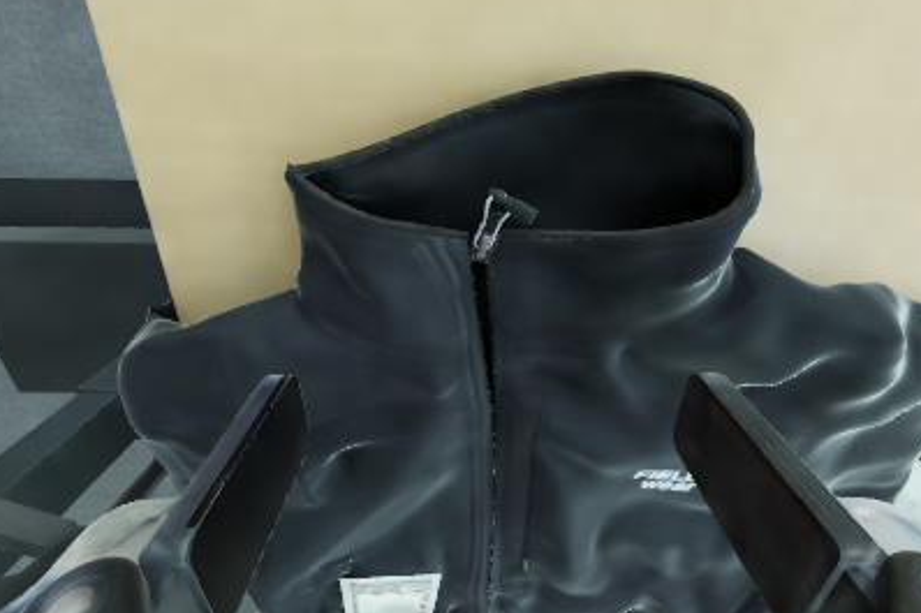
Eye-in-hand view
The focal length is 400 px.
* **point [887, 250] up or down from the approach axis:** down
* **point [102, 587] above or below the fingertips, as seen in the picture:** below
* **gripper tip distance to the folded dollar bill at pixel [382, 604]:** 29.3 centimetres
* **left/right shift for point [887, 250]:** right 22.0 centimetres
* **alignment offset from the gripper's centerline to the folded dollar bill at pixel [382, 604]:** left 6.7 centimetres / down 27.4 centimetres
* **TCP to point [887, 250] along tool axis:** 11.6 centimetres
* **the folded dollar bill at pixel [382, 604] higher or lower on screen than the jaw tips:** lower
